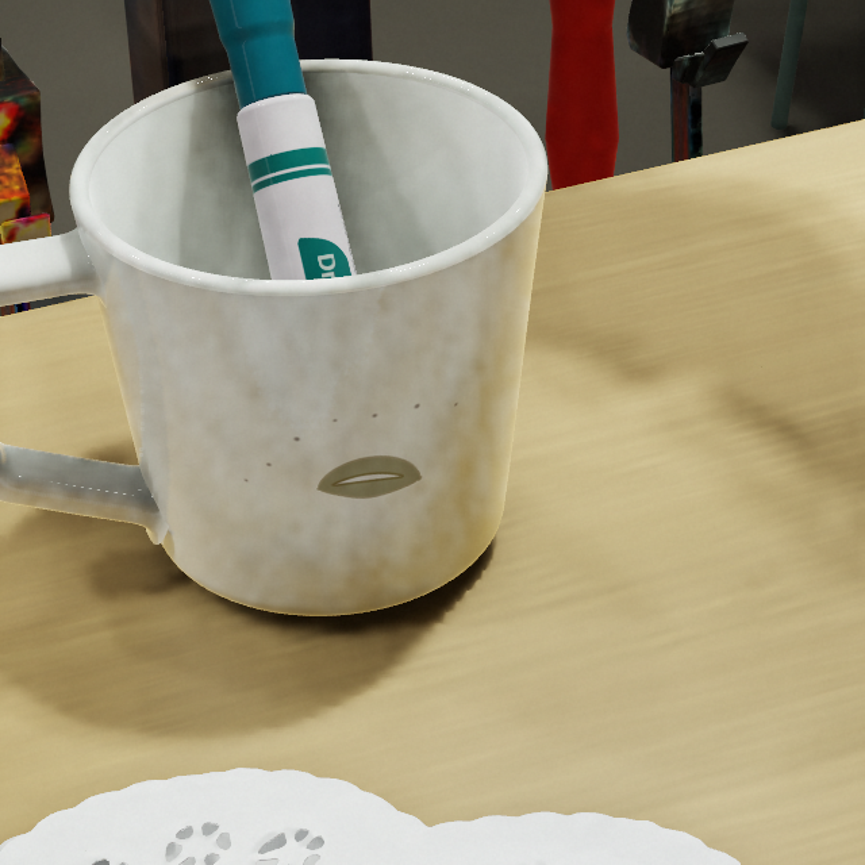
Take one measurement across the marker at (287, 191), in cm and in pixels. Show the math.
Actual span ≈ 1.7 cm
Endpoints: (254, 199), (333, 181)
Apparent span = √((333 - 254)² + (199 - 181)²) = 81 px
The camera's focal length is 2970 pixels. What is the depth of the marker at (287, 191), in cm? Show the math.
Depth = focal length × actual span / apparent span = 2970 × 1.7 / 81 = 62.3 cm
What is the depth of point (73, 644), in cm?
61.2
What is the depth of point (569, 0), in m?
0.919
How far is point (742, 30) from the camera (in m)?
2.524
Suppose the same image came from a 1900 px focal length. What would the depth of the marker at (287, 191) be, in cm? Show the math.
Depth = focal length × actual span / apparent span = 1900 × 1.7 / 81 = 39.9 cm
